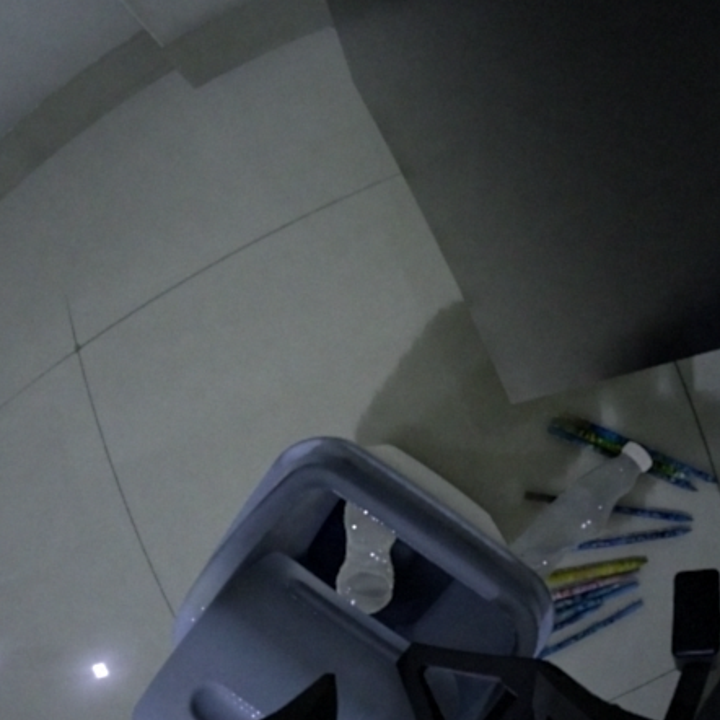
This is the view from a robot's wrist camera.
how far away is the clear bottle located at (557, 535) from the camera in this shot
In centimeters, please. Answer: I'd say 38.6 centimeters.
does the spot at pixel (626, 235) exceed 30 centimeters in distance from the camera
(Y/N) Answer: N
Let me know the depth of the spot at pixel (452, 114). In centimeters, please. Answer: Estimated at 19.9 centimeters.
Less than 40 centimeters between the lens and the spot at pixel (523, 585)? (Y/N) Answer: Y
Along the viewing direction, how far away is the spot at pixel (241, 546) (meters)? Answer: The spot at pixel (241, 546) sits about 0.195 meters away.
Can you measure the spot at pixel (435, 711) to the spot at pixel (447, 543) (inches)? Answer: 3.1 inches or so.
